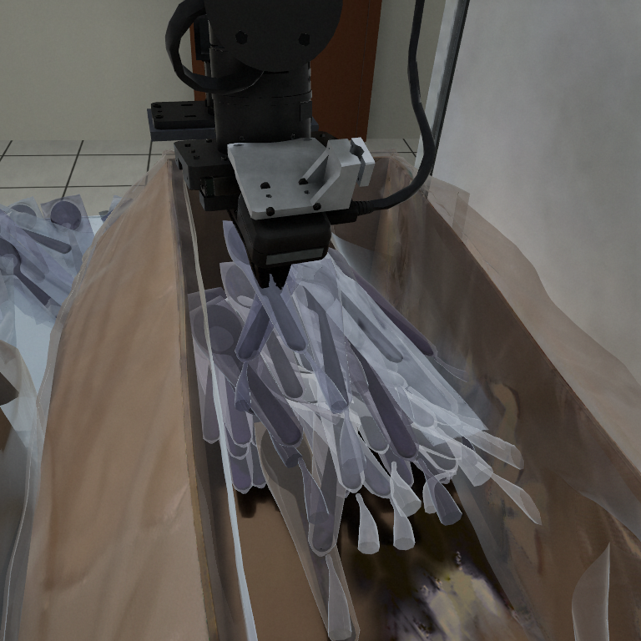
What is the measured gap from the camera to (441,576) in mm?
364

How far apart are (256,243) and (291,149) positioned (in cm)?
6.4

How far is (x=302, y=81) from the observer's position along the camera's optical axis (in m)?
0.333

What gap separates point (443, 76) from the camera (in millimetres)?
579

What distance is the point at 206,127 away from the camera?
2.412ft

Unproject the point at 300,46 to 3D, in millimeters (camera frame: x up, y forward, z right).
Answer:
(115, 251, -8)

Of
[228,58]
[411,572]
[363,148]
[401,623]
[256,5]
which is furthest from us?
[411,572]

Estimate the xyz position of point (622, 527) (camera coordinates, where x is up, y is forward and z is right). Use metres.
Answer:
(-0.094, 0.271, 0.137)

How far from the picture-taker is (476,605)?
0.351 m

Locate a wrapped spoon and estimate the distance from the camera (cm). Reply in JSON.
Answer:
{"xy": [275, 306], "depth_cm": 38.6}

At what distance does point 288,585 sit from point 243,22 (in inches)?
11.79

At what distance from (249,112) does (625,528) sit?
27.9 centimetres

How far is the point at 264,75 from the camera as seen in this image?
12.55 inches

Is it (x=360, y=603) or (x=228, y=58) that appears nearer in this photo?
(x=228, y=58)

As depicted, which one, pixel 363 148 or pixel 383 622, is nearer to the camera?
pixel 363 148

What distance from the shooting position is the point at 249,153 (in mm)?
314

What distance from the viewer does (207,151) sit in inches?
13.95

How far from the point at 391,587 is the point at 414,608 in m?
0.017
